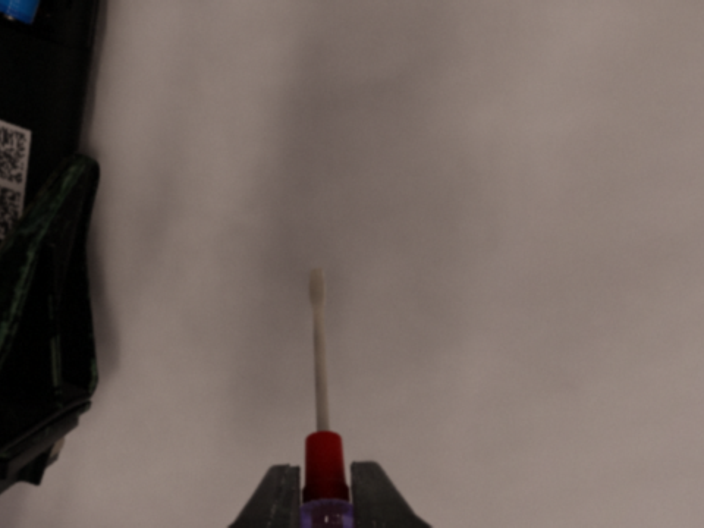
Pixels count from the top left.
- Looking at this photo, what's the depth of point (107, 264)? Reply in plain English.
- From the viewpoint of this photo, point (107, 264) is 9.0 inches away.
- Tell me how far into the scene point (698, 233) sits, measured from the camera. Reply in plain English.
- The estimated depth of point (698, 233) from the camera is 7.7 inches.
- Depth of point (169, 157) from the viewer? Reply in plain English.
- The z-distance from the camera to point (169, 157) is 8.3 inches.
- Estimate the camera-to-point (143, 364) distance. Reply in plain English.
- From where the picture was taken, point (143, 364) is about 9.6 inches away.
